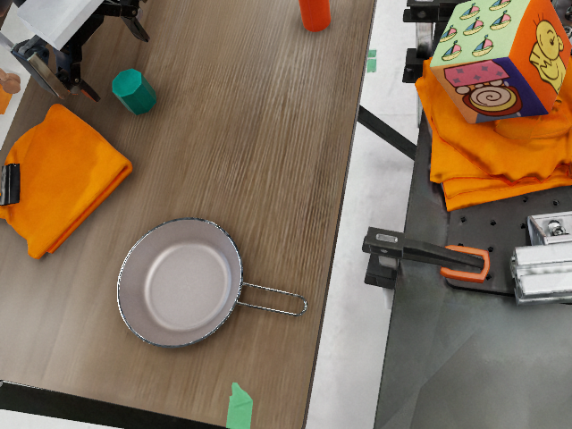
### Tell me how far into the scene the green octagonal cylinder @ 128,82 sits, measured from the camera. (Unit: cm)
67 cm

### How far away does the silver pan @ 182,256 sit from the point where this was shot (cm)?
61 cm

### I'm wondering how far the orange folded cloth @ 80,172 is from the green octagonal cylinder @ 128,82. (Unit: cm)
12 cm

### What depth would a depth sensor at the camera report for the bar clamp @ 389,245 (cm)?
48 cm

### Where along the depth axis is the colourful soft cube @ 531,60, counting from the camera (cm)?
45 cm

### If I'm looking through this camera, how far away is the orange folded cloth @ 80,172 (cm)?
67 cm

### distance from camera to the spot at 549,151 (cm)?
49 cm

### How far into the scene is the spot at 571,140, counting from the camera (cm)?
50 cm

